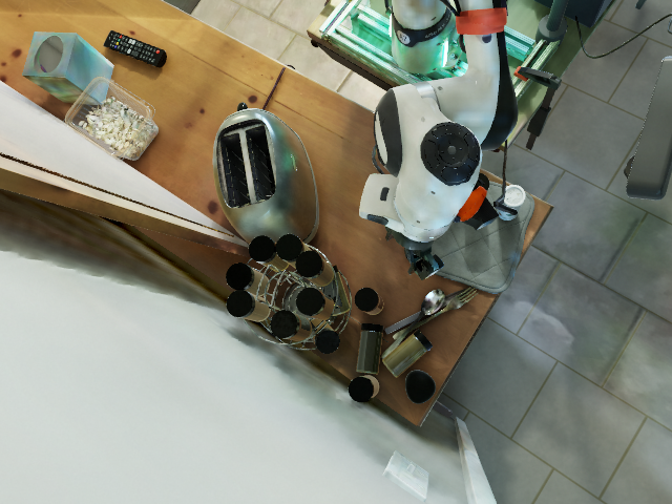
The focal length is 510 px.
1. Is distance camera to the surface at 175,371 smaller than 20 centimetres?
no
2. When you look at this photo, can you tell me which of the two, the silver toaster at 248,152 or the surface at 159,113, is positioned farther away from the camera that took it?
the surface at 159,113
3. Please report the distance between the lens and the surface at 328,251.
roughly 104.7 centimetres
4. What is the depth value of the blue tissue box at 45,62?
roughly 119.7 centimetres
